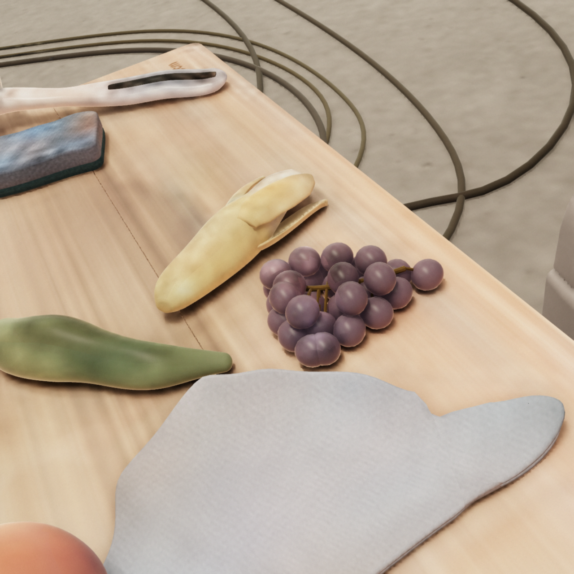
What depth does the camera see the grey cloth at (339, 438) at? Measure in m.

0.349

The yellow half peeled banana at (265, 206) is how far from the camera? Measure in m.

0.467

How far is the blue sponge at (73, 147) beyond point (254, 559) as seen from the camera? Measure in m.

0.280

